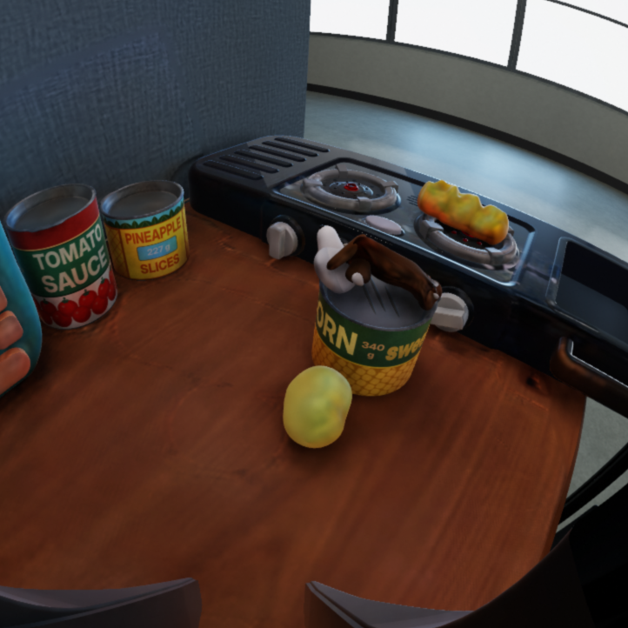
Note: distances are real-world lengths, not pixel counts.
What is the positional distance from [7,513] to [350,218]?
30.6 centimetres

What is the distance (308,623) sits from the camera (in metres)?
0.07

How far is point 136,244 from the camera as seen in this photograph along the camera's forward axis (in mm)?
276

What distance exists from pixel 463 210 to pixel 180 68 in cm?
29.3

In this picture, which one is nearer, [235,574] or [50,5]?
[235,574]

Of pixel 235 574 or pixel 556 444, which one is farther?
pixel 556 444

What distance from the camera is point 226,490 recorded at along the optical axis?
182 mm

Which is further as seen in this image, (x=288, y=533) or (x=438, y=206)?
(x=438, y=206)

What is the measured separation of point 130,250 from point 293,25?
37.5cm

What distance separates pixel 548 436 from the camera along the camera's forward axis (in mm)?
219

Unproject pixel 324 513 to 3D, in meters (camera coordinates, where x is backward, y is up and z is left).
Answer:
(-0.178, -0.095, -0.007)

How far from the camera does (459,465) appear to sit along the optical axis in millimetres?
203

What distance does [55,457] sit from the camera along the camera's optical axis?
178 mm

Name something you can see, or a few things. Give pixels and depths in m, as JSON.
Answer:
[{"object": "yellow lumpy cylinder", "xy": [438, 203], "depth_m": 0.302}, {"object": "tomato sauce can", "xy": [54, 254], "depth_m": 0.211}]

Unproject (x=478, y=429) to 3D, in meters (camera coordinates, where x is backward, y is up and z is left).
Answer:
(-0.222, -0.068, -0.099)

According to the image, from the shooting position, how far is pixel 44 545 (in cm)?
14.0

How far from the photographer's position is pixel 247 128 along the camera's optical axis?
45.5 centimetres

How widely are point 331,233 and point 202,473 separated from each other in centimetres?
13.9
